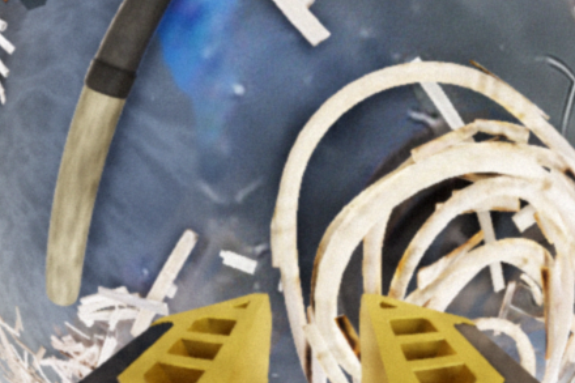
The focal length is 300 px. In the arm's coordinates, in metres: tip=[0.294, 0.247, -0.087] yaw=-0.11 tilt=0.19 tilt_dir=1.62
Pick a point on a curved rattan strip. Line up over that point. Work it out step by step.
Curved rattan strip: pixel (531, 174)
Spot straight below the gripper: (316, 293)
Gap right in the picture ≈ 0.079 m
Gap up in the picture ≈ 0.043 m
Picture right, in the arm's axes = (cos(yaw), sin(yaw)) = (cos(-0.11), sin(-0.11)) = (0.994, -0.110)
Picture up, in the arm's axes = (-sin(yaw), cos(yaw)) = (0.110, 0.994)
Move = gap right · picture right + gap up · picture up = 0.079 · (0.994, -0.110) + 0.043 · (0.110, 0.994) = (0.083, 0.034) m
Goal = tip + move = (0.294, 0.247) + (0.083, 0.034) = (0.377, 0.281) m
Length of the move = √(0.083² + 0.034²) = 0.090 m
Lined up already (within 0.02 m)? 0.090 ≥ 0.02, so no
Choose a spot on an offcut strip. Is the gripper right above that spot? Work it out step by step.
Offcut strip: pixel (164, 286)
Spot straight below the gripper: (316, 293)
Gap right in the picture ≈ -0.093 m
Gap up in the picture ≈ -0.032 m (measured parallel to the ground, though from here the point appears above the landing spot)
Picture right, in the arm's axes = (cos(yaw), sin(yaw)) = (cos(-0.11), sin(-0.11)) = (0.994, -0.110)
Picture up, in the arm's axes = (-sin(yaw), cos(yaw)) = (0.110, 0.994)
Move = gap right · picture right + gap up · picture up = -0.093 · (0.994, -0.110) + (-0.032) · (0.110, 0.994) = (-0.096, -0.022) m
Goal = tip + move = (0.294, 0.247) + (-0.096, -0.022) = (0.198, 0.225) m
Length of the move = √((-0.096)² + (-0.022)²) = 0.098 m
Lined up (within 0.02 m)? 0.098 ≥ 0.02, so no
